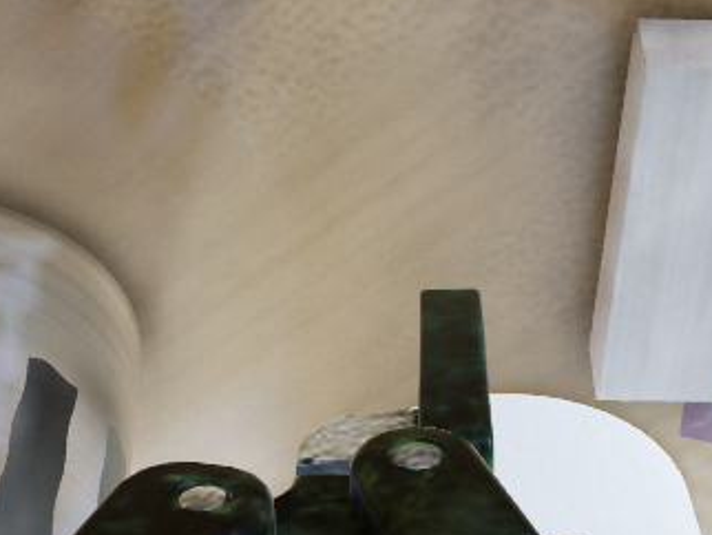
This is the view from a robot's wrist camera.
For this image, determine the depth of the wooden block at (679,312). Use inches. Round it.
10 in.
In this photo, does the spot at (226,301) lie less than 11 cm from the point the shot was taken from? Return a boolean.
False
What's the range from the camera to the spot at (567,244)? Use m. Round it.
0.25 m.
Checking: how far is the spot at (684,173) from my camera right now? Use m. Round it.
0.22 m.
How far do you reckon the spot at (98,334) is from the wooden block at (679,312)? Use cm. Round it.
10 cm.
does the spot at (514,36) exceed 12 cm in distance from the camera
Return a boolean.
True
